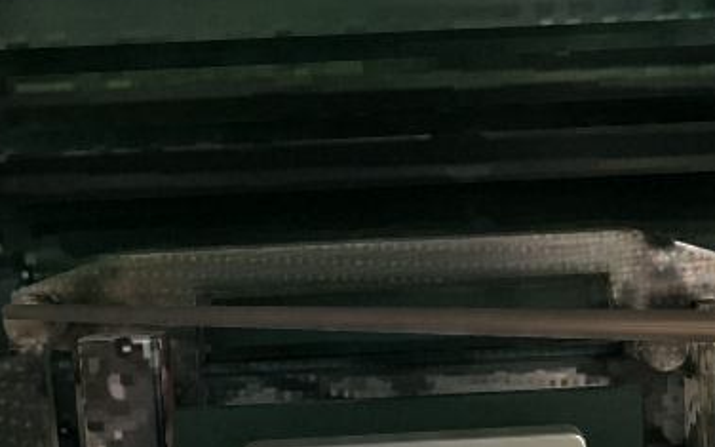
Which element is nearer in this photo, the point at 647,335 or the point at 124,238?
the point at 647,335

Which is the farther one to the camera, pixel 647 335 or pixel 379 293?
pixel 379 293

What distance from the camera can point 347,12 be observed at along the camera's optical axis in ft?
0.30

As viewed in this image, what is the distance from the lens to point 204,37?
0.09 m

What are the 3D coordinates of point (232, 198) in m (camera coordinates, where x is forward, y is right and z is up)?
(0.102, -0.017, 0.003)

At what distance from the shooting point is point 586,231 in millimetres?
91

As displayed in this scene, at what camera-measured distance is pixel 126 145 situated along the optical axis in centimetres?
10.3

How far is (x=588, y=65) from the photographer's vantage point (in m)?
0.09

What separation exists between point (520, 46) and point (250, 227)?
1.73 inches

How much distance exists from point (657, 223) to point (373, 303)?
4.0cm

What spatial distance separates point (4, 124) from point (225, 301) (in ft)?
0.11

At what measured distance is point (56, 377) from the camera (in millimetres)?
106

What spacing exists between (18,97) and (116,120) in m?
0.01

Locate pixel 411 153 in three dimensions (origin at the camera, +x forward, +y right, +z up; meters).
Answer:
(0.092, 0.007, 0.009)

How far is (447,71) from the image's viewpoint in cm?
9.1

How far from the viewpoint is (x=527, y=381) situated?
9.5 cm

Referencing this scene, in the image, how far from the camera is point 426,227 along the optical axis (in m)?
0.10

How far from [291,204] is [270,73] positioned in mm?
18

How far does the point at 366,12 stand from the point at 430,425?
0.05 m

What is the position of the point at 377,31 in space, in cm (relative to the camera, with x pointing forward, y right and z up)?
(9.1, 0.3, 2.4)

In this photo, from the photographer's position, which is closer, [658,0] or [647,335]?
[647,335]
